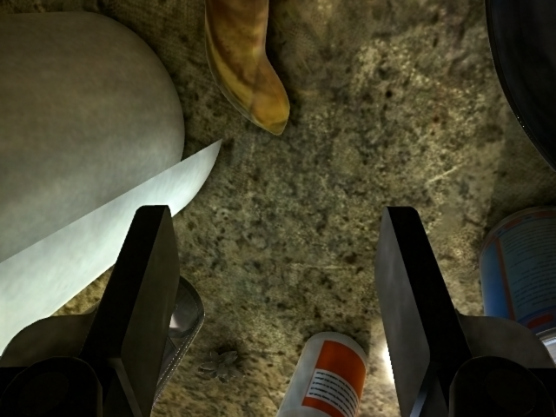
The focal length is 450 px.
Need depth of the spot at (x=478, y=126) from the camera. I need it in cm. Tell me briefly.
Its depth is about 25.3 cm.
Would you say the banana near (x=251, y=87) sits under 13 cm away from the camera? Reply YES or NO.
NO
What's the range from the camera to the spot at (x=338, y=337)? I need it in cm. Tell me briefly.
That's 33.7 cm.
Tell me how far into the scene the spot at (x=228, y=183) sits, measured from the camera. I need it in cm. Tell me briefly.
Looks like 32.2 cm.
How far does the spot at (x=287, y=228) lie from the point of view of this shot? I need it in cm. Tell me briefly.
That's 32.1 cm.
